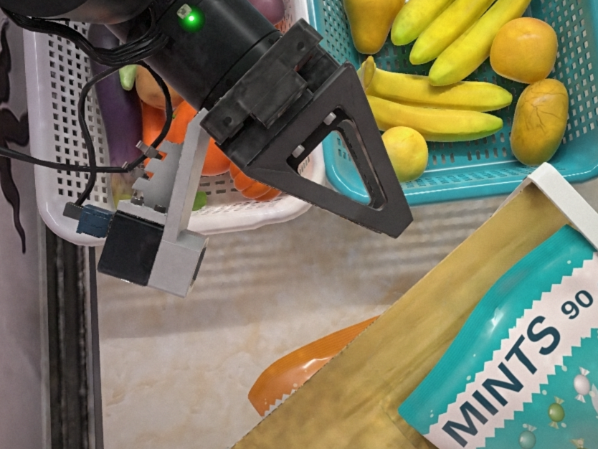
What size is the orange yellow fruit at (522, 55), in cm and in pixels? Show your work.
Actual span ≈ 6.1 cm
Edges: (514, 80), (535, 18)
Apparent span = √((535 - 514)² + (80 - 18)²) = 65 px
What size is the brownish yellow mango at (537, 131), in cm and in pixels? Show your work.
Actual span ≈ 8.5 cm
Edges: (531, 165), (548, 78)
Apparent span = √((548 - 531)² + (165 - 78)²) = 89 px
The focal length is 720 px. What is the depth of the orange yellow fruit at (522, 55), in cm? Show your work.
Distance = focal length · actual span / apparent span = 720 · 6.1 / 65 = 67.6 cm
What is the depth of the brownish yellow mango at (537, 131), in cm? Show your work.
Distance = focal length · actual span / apparent span = 720 · 8.5 / 89 = 68.8 cm
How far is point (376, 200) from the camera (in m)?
0.389
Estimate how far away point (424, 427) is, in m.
0.374
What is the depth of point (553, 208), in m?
0.399
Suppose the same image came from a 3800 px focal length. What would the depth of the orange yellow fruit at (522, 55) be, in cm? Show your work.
Distance = focal length · actual span / apparent span = 3800 · 6.1 / 65 = 356.6 cm
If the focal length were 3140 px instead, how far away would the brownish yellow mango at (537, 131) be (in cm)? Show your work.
Distance = focal length · actual span / apparent span = 3140 · 8.5 / 89 = 299.9 cm
